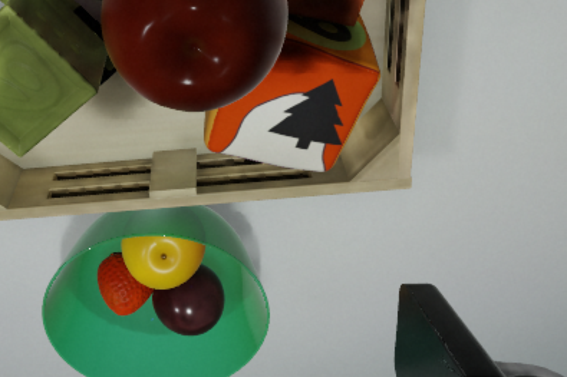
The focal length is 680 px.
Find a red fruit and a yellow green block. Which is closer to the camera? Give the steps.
Red fruit: pixel (190, 20), depth ≈ 24.5 cm
Yellow green block: pixel (20, 85), depth ≈ 30.5 cm
Depths: 24.5 < 30.5
Answer: red fruit
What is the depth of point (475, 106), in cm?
46.5
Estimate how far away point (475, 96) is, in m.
0.46
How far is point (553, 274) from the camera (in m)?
0.55
